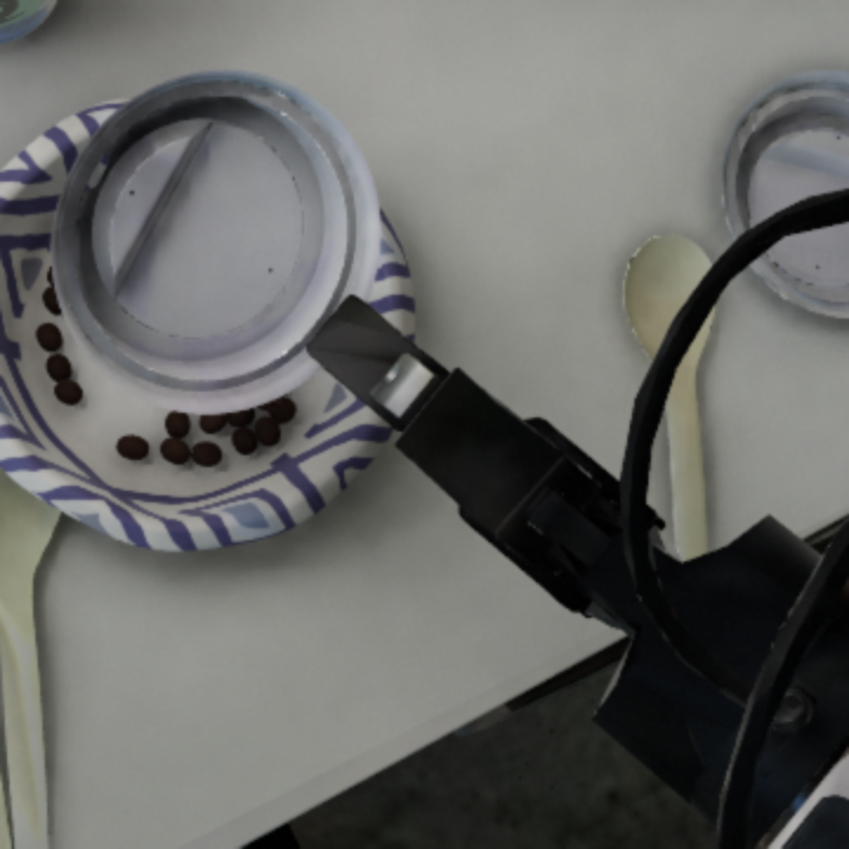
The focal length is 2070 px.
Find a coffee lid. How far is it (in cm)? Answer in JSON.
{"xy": [237, 300], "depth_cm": 58.1}
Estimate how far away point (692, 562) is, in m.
0.528
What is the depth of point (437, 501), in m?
0.713
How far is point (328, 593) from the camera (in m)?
0.697
